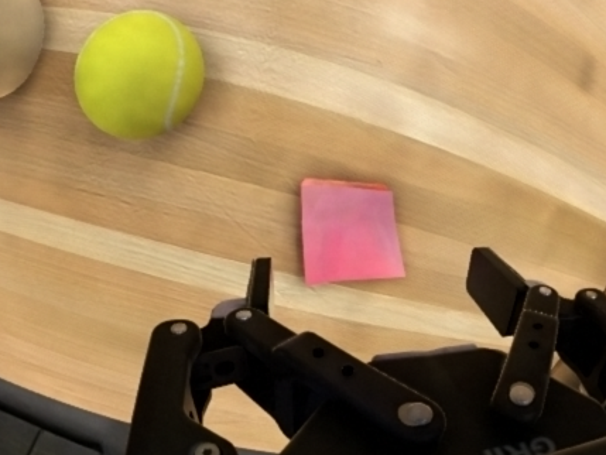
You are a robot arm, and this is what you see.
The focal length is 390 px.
The approach depth from the fingertips to the point at 591,238 is about 7.1 centimetres.
To bring the tool in line with the point at 591,238, nudge it right.
